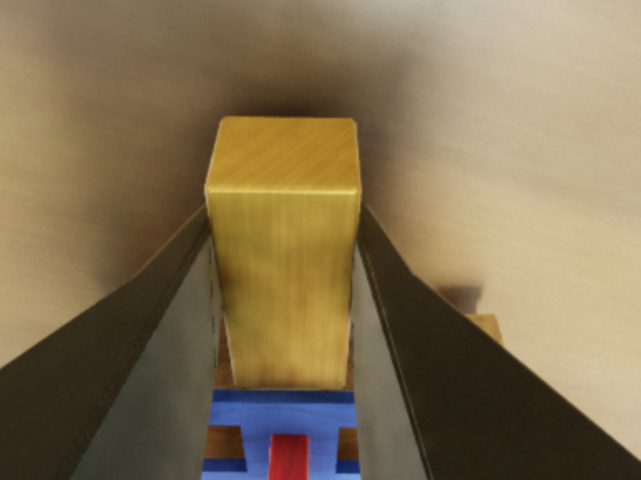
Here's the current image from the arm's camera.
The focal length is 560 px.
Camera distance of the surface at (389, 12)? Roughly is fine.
9 cm

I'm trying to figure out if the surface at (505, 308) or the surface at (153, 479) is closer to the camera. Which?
the surface at (153, 479)

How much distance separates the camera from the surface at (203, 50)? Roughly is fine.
9 cm

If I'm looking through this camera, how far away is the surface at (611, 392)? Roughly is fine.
17 cm

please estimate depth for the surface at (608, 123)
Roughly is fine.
10 cm

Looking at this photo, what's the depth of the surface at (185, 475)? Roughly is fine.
8 cm

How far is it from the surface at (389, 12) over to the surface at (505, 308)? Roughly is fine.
8 cm

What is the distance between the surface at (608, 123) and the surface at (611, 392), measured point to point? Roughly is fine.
10 cm

